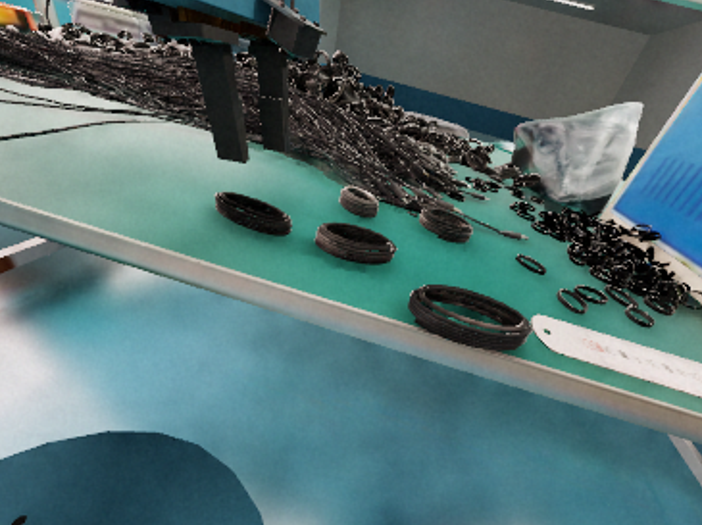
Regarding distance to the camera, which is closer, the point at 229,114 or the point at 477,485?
the point at 229,114

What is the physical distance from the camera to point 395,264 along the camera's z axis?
0.756 ft

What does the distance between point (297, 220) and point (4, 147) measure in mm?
256

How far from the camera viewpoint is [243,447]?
777 mm

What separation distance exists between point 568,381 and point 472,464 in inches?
33.36

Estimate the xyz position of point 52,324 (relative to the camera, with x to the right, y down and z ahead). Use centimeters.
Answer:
(-90.2, 18.5, 99.8)

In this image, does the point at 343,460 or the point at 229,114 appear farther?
the point at 343,460

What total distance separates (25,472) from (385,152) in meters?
0.68

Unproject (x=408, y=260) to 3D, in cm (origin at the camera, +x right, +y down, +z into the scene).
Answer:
(5.2, -0.3, 23.9)

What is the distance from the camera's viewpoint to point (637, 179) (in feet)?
1.20

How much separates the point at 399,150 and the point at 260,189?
223mm

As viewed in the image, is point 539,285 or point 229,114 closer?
point 229,114

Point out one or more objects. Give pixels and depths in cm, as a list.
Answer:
- ruler [651, 370]: 17.2 cm

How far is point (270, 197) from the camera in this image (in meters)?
0.29

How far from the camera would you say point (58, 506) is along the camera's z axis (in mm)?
431

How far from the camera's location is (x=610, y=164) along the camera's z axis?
0.42 metres

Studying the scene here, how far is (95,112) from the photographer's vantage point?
16.19 inches

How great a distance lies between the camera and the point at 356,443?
32.10 inches
